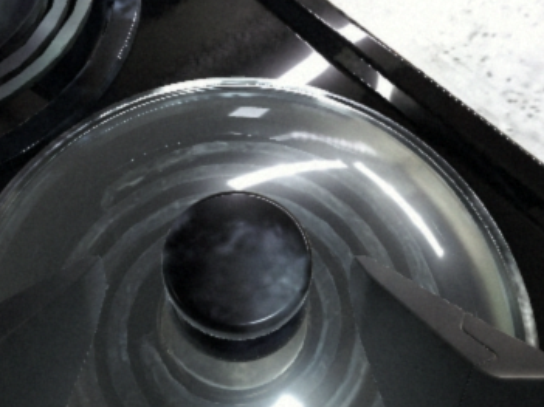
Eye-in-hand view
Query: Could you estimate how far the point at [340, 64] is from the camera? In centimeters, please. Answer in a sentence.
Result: The point at [340, 64] is at a depth of 22.2 cm.
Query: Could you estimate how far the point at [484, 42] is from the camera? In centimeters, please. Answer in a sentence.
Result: The point at [484, 42] is at a depth of 30.5 cm.
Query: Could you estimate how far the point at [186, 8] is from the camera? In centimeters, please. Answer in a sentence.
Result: The point at [186, 8] is at a depth of 23.4 cm.
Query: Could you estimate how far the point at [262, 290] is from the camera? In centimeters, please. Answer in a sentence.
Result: The point at [262, 290] is at a depth of 9.9 cm.
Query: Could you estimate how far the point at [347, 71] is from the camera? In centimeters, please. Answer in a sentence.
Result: The point at [347, 71] is at a depth of 22.0 cm.
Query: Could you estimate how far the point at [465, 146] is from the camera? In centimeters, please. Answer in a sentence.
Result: The point at [465, 146] is at a depth of 19.7 cm.
